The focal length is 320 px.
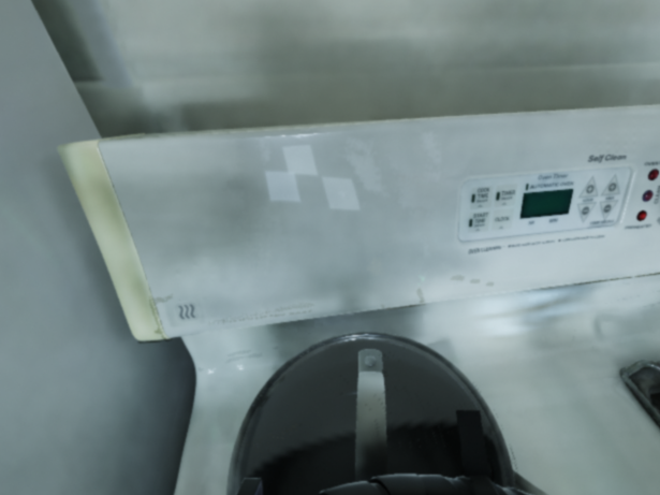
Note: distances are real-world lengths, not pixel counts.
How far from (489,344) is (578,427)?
10.9 cm

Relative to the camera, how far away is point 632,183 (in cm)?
23.8

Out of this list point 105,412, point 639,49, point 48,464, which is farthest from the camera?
point 639,49

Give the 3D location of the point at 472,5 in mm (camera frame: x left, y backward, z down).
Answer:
(-164, -339, -276)

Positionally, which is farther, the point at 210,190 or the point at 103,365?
the point at 103,365

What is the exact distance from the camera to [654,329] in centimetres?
37.3

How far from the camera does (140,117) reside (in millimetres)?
392

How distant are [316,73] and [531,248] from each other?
30.2 centimetres

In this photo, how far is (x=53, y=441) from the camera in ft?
0.728

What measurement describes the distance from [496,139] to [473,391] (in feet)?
0.587

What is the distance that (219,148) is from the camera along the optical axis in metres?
0.207

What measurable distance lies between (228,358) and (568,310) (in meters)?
0.404

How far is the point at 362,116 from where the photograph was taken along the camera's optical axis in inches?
16.17

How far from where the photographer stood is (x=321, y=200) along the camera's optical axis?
227 millimetres

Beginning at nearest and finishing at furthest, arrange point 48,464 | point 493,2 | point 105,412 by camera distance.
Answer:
point 48,464 → point 105,412 → point 493,2

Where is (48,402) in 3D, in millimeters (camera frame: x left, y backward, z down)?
(171, -221, 94)

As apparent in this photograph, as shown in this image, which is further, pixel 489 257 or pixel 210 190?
pixel 489 257

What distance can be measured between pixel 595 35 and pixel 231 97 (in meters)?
0.463

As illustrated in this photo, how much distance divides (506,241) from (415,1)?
28.2 centimetres

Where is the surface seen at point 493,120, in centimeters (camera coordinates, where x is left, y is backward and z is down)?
(-11.6, -21.2, -9.0)

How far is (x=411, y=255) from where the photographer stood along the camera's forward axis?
251mm

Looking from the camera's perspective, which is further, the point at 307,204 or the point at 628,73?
the point at 628,73

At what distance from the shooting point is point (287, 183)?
0.722 ft
